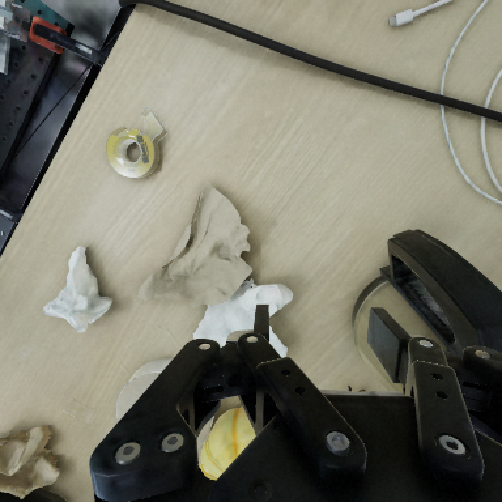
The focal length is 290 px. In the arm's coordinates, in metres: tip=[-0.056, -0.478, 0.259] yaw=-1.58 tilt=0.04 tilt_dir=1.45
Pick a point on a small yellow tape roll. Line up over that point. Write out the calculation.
Small yellow tape roll: at (153, 126)
Where the gripper would land: (295, 248)
Gap right in the picture ≈ -0.160 m
Gap up in the picture ≈ 0.136 m
Picture right, in the arm's axes = (cos(yaw), sin(yaw)) = (cos(-1.58), sin(-1.58)) = (-0.009, -1.000)
Picture up, in the arm's axes = (-sin(yaw), cos(yaw)) = (1.000, -0.009)
Move = gap right × picture right + gap up × picture up = -0.160 × (-0.009, -1.000) + 0.136 × (1.000, -0.009) = (0.137, 0.159) m
New position = tip + move = (-0.056, -0.478) + (0.137, 0.159) = (0.081, -0.319) m
Length of the move = √(0.137² + 0.159²) = 0.210 m
Lined up before the move (within 0.02 m)? 0.210 ≥ 0.02, so no
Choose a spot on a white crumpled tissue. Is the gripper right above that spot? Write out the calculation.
White crumpled tissue: at (83, 298)
Where the gripper would land: (295, 248)
Gap right in the picture ≈ -0.252 m
Gap up in the picture ≈ -0.060 m
Picture right, in the arm's axes = (cos(yaw), sin(yaw)) = (cos(-1.58), sin(-1.58)) = (-0.009, -1.000)
Picture up, in the arm's axes = (-sin(yaw), cos(yaw)) = (1.000, -0.009)
Move = gap right × picture right + gap up × picture up = -0.252 × (-0.009, -1.000) + (-0.060) × (1.000, -0.009) = (-0.058, 0.253) m
New position = tip + move = (-0.056, -0.478) + (-0.058, 0.253) = (-0.114, -0.225) m
Length of the move = √((-0.058)² + 0.253²) = 0.260 m
Lined up (within 0.02 m)? 0.260 ≥ 0.02, so no
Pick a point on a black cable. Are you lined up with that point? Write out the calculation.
Black cable: at (375, 79)
Where the gripper would land: (295, 248)
Gap right in the picture ≈ 0.074 m
Gap up in the picture ≈ 0.182 m
Picture right, in the arm's axes = (cos(yaw), sin(yaw)) = (cos(-1.58), sin(-1.58)) = (-0.009, -1.000)
Picture up, in the arm's axes = (-sin(yaw), cos(yaw)) = (1.000, -0.009)
Move = gap right × picture right + gap up × picture up = 0.074 × (-0.009, -1.000) + 0.182 × (1.000, -0.009) = (0.181, -0.076) m
New position = tip + move = (-0.056, -0.478) + (0.181, -0.076) = (0.125, -0.554) m
Length of the move = √(0.181² + (-0.076)²) = 0.196 m
Lined up (within 0.02 m)? 0.196 ≥ 0.02, so no
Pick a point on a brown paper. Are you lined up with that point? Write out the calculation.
Brown paper: at (196, 276)
Where the gripper would land: (295, 248)
Gap right in the picture ≈ -0.120 m
Gap up in the picture ≈ -0.035 m
Picture right, in the arm's axes = (cos(yaw), sin(yaw)) = (cos(-1.58), sin(-1.58)) = (-0.009, -1.000)
Picture up, in the arm's axes = (-sin(yaw), cos(yaw)) = (1.000, -0.009)
Move = gap right × picture right + gap up × picture up = -0.120 × (-0.009, -1.000) + (-0.035) × (1.000, -0.009) = (-0.034, 0.120) m
New position = tip + move = (-0.056, -0.478) + (-0.034, 0.120) = (-0.090, -0.358) m
Length of the move = √((-0.034)² + 0.120²) = 0.125 m
Lined up (within 0.02 m)? 0.125 ≥ 0.02, so no
